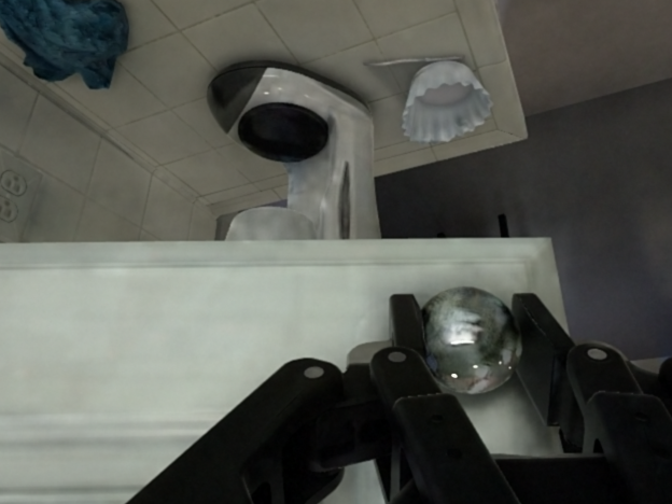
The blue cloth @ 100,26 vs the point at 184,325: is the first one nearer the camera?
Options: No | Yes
No
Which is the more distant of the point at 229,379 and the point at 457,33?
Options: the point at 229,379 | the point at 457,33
the point at 457,33
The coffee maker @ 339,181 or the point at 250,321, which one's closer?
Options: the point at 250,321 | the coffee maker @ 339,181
the point at 250,321
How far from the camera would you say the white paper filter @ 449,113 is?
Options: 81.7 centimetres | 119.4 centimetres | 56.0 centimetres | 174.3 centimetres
81.7 centimetres
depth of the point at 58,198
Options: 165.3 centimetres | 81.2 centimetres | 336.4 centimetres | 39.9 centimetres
81.2 centimetres
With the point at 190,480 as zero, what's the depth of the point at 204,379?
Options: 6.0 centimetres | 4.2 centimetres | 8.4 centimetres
8.4 centimetres
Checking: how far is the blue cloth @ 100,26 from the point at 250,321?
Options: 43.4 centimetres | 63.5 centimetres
63.5 centimetres
